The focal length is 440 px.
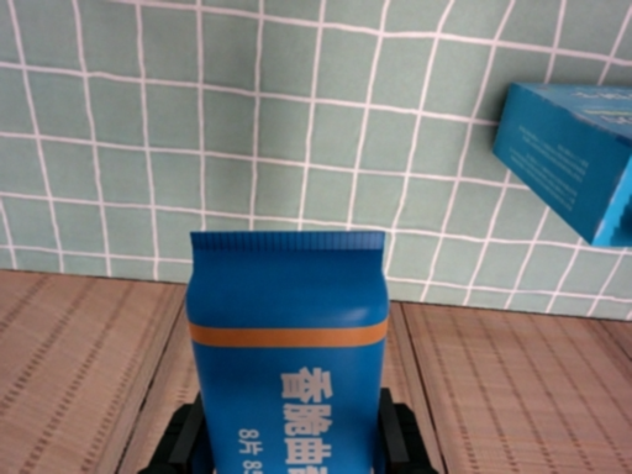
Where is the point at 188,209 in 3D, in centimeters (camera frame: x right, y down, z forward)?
(-10.1, -2.2, 34.6)

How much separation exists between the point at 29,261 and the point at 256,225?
194mm

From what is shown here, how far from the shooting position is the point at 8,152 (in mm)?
320

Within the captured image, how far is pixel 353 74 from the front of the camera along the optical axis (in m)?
0.30

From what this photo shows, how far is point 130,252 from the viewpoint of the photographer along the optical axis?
0.36 m

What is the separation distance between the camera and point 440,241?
36.4 cm

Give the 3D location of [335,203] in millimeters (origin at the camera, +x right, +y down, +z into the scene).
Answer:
(15, -27, 347)

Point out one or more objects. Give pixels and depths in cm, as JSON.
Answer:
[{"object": "biscuit packet", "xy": [294, 351], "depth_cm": 11.1}]

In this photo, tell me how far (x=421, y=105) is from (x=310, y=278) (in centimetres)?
23.8

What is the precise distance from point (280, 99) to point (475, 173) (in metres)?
0.16

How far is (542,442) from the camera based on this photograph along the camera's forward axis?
0.74m

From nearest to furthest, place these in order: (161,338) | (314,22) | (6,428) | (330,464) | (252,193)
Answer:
1. (330,464)
2. (314,22)
3. (252,193)
4. (6,428)
5. (161,338)

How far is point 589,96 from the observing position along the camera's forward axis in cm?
26.5

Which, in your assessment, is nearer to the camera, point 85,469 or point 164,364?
point 85,469

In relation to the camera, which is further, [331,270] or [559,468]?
[559,468]

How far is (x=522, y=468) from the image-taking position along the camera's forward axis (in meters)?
0.70

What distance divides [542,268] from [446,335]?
0.61 meters

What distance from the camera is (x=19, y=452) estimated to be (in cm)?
55.8
